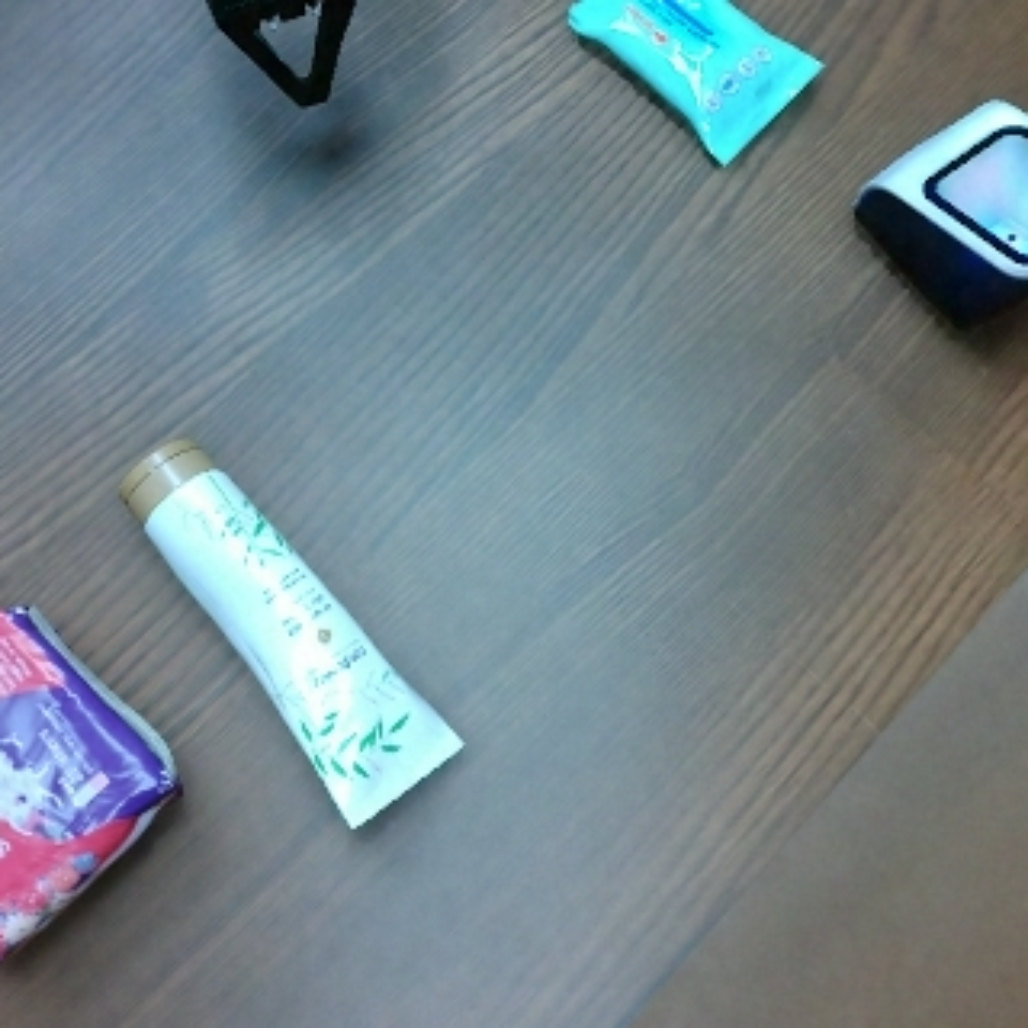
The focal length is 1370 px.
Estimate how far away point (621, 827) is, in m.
0.685
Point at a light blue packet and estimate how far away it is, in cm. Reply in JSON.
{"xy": [695, 53], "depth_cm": 77.1}
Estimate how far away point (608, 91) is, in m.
0.795
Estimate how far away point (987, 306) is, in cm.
71.6
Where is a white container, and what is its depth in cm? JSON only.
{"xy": [322, 640], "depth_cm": 66.0}
